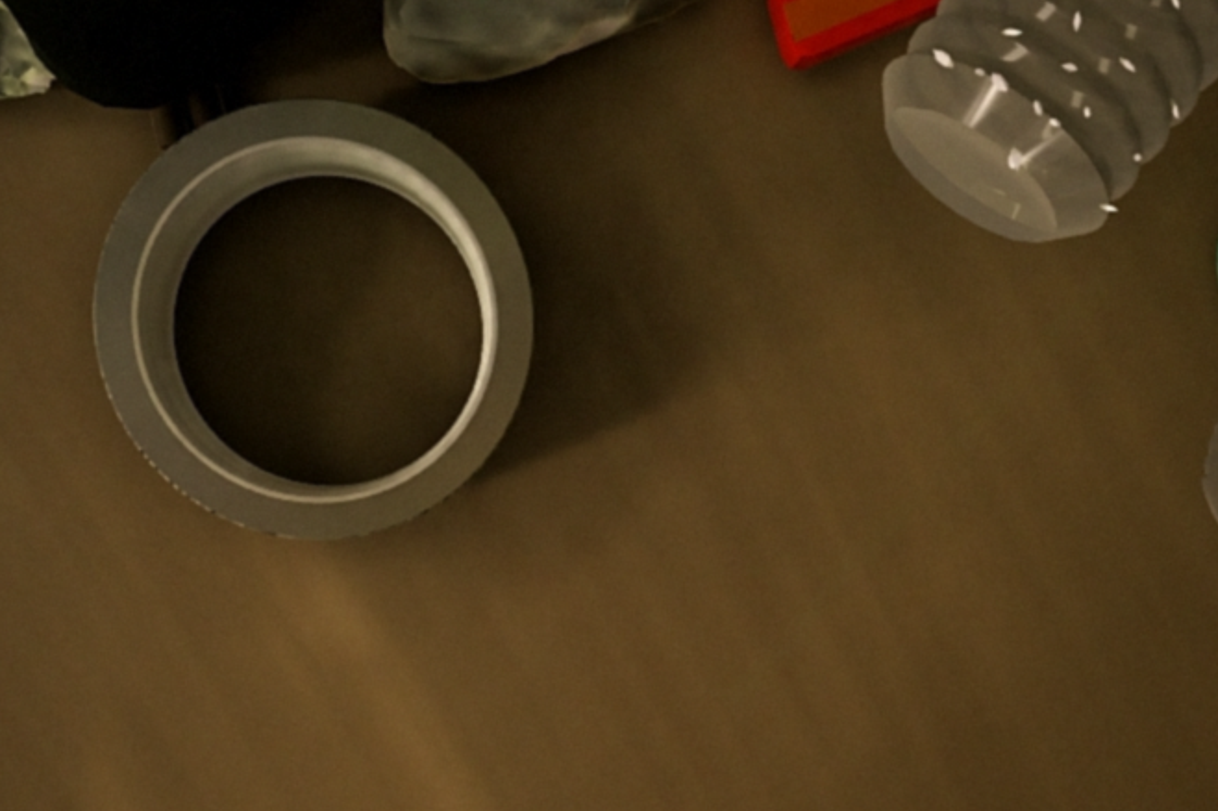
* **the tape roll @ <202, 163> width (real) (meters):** 0.095
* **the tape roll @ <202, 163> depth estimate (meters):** 0.285
